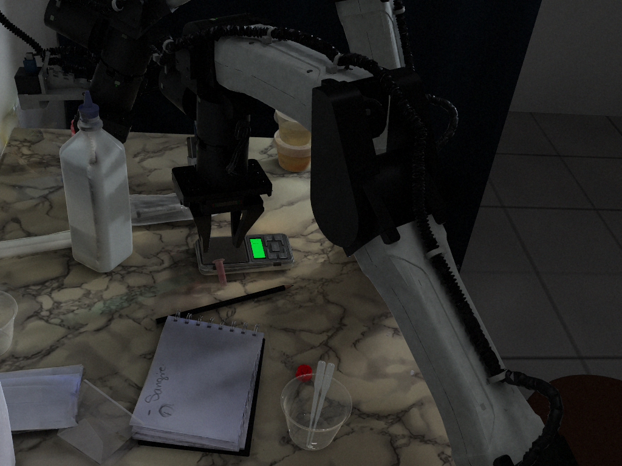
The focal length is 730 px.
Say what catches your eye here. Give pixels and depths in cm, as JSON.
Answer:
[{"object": "black pencil", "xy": [210, 307], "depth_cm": 85.2}, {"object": "long white packet", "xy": [27, 245], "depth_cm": 90.1}, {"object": "white plastic bottle", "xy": [107, 241], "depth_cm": 85.3}, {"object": "translucent plastic utensil", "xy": [330, 368], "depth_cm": 72.3}, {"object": "white spiral notebook", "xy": [206, 378], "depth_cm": 75.6}, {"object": "clear plastic sleeve", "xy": [96, 408], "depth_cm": 71.1}]

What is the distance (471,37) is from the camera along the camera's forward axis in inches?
60.93

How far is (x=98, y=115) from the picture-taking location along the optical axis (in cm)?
78.7

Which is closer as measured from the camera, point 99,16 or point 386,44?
point 386,44

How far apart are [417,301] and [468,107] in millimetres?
1183

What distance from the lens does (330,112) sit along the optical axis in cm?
53.7

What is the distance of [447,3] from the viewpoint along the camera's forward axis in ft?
4.84

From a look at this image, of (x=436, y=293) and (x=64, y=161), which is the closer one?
(x=436, y=293)

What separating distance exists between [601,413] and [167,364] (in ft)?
2.60

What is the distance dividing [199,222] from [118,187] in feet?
0.35

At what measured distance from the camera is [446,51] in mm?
1536

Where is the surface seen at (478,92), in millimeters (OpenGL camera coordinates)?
(373, 314, -1623)

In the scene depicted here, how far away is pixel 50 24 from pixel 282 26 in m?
0.67

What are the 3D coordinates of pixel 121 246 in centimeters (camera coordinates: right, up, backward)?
(-23.0, -1.6, -88.2)

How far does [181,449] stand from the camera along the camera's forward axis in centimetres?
70.3

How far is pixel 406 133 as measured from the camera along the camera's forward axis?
597mm

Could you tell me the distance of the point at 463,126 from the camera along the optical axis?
1680mm

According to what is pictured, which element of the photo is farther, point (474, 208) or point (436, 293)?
point (474, 208)
